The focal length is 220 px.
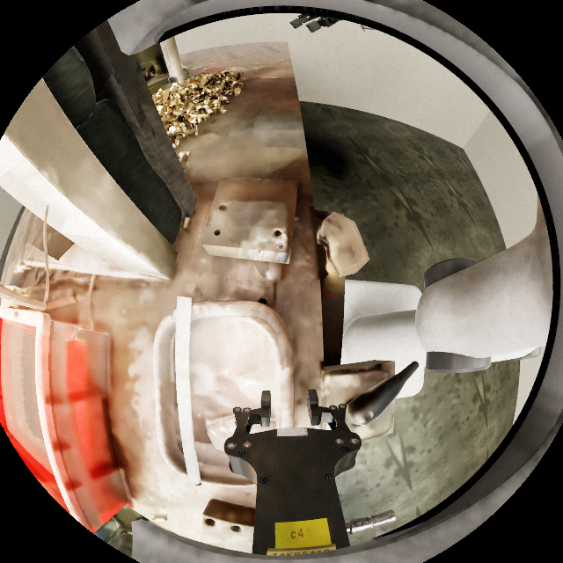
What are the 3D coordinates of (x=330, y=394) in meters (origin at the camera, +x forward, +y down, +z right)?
(0.219, 0.128, 0.055)

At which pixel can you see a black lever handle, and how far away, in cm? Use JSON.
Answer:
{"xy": [357, 409], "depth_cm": 18.2}

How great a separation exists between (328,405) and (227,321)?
0.15 meters

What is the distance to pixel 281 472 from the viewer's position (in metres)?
0.09

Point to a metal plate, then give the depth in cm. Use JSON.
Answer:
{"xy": [260, 226], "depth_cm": 26.3}

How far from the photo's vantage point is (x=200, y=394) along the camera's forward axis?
20.9 centimetres

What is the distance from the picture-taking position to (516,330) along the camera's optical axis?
10.8 cm

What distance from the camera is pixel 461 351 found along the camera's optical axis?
0.19 m

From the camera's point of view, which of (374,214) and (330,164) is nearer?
(374,214)

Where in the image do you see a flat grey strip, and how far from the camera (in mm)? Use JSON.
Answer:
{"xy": [185, 404], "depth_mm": 181}

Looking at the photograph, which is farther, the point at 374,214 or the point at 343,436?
the point at 374,214

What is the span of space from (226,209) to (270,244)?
0.08 m

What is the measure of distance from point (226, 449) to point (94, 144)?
9.79 inches

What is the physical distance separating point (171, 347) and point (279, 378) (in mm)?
129

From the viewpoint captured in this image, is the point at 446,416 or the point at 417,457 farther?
the point at 446,416

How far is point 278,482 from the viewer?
0.08 m

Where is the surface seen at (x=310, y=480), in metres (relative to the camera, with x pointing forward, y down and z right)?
(0.082, 0.109, 0.016)

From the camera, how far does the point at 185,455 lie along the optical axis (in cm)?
16.2

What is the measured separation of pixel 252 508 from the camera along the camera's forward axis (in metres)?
0.17

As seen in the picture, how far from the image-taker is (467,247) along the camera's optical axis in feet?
3.95
